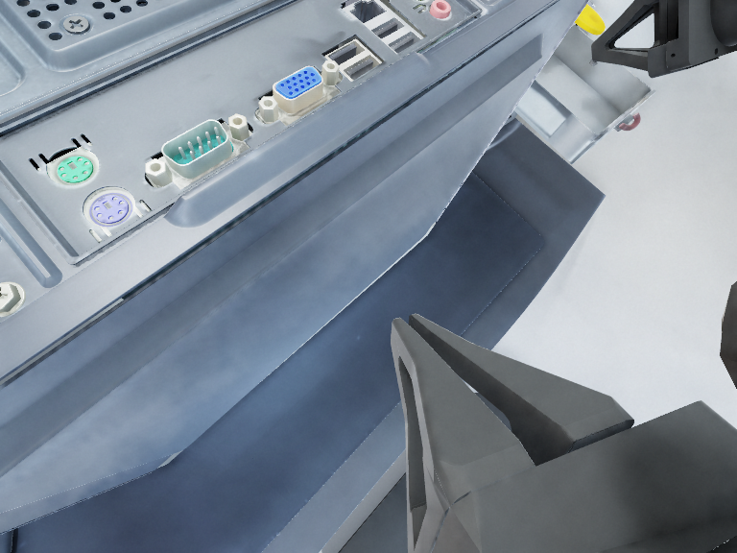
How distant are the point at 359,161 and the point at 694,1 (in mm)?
273

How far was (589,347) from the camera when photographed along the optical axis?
750 millimetres

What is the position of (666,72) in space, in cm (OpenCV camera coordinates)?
(21.4, -14.6, 25.9)

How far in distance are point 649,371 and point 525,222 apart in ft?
1.491

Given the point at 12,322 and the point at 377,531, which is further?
the point at 377,531

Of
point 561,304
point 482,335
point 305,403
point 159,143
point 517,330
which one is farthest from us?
point 517,330

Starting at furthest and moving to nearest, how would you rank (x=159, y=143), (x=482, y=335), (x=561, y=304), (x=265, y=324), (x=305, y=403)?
(x=561, y=304), (x=482, y=335), (x=305, y=403), (x=265, y=324), (x=159, y=143)

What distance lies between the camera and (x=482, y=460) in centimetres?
7.4

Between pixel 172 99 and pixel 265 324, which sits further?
pixel 265 324

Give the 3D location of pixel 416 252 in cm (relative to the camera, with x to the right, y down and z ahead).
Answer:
(5.6, -2.8, 42.4)

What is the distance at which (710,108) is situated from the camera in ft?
1.263

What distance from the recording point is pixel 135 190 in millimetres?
94

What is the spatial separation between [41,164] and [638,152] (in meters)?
0.580

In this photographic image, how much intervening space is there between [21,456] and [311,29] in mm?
151

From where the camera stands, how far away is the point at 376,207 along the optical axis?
0.161 metres

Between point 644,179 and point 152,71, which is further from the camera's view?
point 644,179

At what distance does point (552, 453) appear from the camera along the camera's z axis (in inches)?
3.35

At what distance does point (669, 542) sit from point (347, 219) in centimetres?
12.2

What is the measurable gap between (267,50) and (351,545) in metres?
0.871

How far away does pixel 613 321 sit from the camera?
66.1 cm

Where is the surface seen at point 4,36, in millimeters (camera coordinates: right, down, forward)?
(-103, -68, 102)

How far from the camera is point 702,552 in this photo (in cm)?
6.2

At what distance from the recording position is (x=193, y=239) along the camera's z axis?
9.1cm
